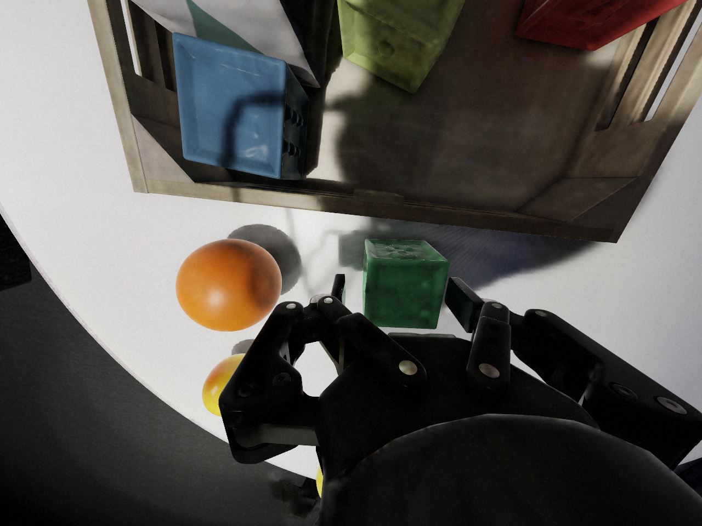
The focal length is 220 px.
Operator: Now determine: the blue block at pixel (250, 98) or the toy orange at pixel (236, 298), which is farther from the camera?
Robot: The toy orange
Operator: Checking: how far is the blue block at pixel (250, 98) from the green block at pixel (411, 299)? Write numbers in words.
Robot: One hundred fifty-two millimetres
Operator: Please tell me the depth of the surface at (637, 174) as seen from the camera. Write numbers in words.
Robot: One hundred twenty-two millimetres
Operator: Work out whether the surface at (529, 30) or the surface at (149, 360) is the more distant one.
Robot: The surface at (149, 360)
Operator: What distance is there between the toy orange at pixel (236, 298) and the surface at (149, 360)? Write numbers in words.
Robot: Two hundred twelve millimetres
